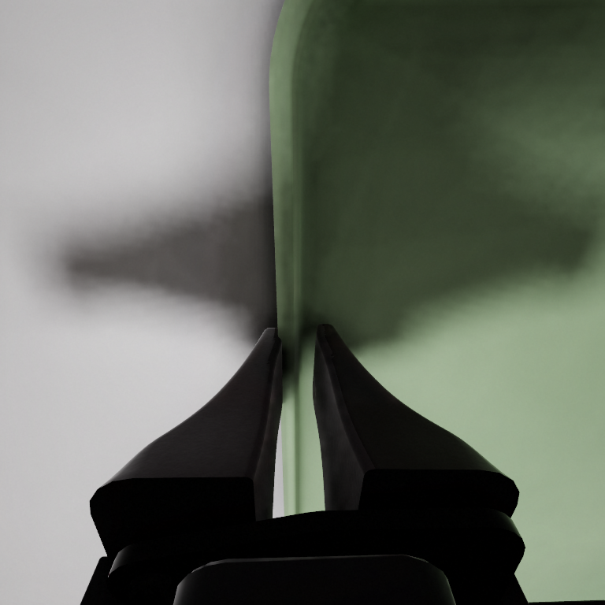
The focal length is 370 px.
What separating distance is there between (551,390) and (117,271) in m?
0.16

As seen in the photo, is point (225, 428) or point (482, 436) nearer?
point (225, 428)

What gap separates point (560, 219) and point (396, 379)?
72mm

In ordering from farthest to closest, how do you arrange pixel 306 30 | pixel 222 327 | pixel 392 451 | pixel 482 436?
pixel 482 436
pixel 222 327
pixel 306 30
pixel 392 451

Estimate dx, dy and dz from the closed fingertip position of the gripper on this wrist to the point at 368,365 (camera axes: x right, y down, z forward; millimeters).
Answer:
(25, 7, 7)

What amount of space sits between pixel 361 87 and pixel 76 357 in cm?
11.8

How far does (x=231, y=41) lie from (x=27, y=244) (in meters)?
0.08

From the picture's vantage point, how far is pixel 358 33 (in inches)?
3.26

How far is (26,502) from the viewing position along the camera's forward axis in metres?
0.15

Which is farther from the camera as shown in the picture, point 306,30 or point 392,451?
point 306,30

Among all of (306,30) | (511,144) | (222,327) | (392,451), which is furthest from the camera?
(222,327)

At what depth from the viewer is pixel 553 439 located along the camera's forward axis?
0.511ft

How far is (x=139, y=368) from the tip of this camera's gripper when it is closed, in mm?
55

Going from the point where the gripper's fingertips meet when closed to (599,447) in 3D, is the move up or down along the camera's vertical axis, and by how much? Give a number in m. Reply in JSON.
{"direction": "down", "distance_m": 0.048}

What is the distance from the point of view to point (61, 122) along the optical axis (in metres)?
0.09

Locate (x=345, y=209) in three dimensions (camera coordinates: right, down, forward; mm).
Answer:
(12, -26, 102)

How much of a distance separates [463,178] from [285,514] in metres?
0.14

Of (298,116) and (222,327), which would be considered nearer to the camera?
(298,116)

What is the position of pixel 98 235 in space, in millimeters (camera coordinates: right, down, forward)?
(-57, -19, 103)

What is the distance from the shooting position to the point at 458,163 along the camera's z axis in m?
0.10

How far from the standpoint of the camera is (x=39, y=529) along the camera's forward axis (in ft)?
0.54

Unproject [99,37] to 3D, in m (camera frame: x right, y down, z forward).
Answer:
(-0.045, -0.059, 0.082)

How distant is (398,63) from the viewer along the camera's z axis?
0.09 metres

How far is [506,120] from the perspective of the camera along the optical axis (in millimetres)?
94

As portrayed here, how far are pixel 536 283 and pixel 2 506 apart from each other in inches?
8.87

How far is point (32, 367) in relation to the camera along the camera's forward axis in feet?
0.40

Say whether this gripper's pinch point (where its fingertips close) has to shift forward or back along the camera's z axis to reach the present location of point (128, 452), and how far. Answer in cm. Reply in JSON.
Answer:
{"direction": "forward", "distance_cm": 2.2}
